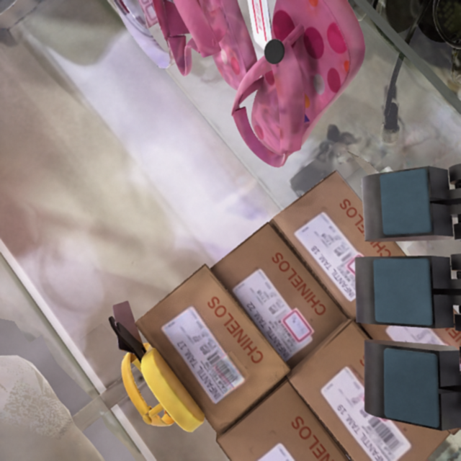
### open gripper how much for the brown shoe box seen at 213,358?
Roughly 0.064 metres.

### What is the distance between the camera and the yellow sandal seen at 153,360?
Somewhere near 0.229 metres.

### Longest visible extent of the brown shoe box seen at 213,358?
around 0.094 metres

